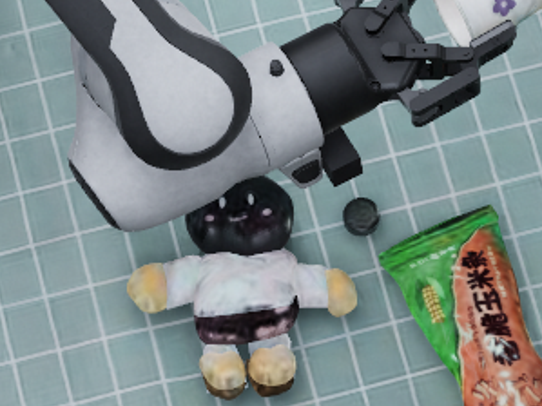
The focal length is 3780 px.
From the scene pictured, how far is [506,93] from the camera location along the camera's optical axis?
317.0 cm

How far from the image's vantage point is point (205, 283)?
120.54 inches

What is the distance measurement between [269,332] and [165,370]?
0.095 metres

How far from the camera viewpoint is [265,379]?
3.045 metres

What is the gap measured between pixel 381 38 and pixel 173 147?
0.239 metres

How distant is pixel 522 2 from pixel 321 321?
1.229 feet

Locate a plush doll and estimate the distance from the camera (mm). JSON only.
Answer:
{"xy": [252, 287], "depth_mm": 3050}

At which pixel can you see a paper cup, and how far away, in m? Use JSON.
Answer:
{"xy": [470, 4], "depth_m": 2.842}

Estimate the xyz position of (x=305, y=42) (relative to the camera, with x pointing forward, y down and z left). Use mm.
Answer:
(2835, -120, -26)

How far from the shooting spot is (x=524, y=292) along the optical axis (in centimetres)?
310.2

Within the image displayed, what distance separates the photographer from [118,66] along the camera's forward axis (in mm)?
2668

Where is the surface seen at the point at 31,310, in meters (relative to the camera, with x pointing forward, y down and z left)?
(3.103, 0.088, 0.196)

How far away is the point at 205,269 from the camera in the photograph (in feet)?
10.064

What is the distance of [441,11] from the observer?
290.5cm

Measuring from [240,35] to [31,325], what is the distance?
310 mm

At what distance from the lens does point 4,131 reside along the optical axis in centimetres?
316.3
